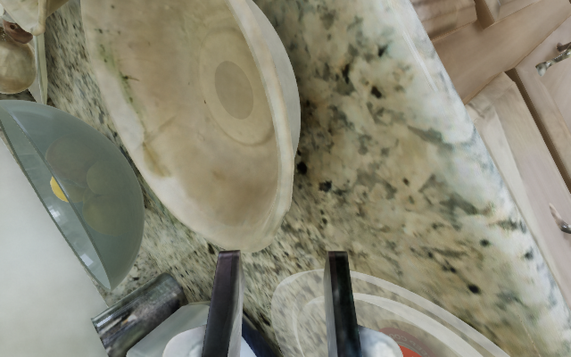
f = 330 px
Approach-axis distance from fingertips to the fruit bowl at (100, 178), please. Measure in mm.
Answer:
roughly 213mm
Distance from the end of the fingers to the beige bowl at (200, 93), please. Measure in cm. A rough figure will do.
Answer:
roughly 20cm
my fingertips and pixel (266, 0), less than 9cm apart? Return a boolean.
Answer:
false
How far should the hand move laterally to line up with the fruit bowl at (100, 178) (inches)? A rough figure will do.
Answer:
left 8in
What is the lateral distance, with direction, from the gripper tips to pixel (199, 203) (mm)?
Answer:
left 70mm
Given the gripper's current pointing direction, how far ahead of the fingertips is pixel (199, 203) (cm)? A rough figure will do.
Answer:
roughly 12cm
